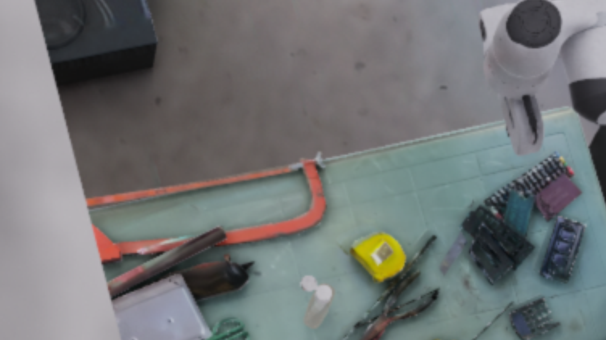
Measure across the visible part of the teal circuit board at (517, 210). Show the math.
Real size ≈ 5.3 cm
Edges: (513, 230), (521, 195)
Size in the image = √((521 - 513)² + (230 - 195)²) = 36 px
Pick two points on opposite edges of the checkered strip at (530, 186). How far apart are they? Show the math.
Real size ≈ 13.6 cm
Edges: (493, 212), (566, 162)
Size in the image = √((566 - 493)² + (212 - 162)²) = 88 px
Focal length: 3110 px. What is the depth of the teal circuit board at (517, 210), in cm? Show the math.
Depth = focal length × real size / size in the image = 3110 × 5.3 / 36 = 457.9 cm
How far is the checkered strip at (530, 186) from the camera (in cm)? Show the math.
Depth = focal length × real size / size in the image = 3110 × 13.6 / 88 = 480.6 cm
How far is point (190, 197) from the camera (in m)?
4.50
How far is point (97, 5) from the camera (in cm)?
524.0
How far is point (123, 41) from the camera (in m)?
5.22
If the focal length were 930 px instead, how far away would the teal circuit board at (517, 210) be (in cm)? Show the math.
Depth = focal length × real size / size in the image = 930 × 5.3 / 36 = 136.9 cm
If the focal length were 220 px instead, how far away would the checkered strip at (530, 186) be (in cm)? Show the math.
Depth = focal length × real size / size in the image = 220 × 13.6 / 88 = 34.0 cm
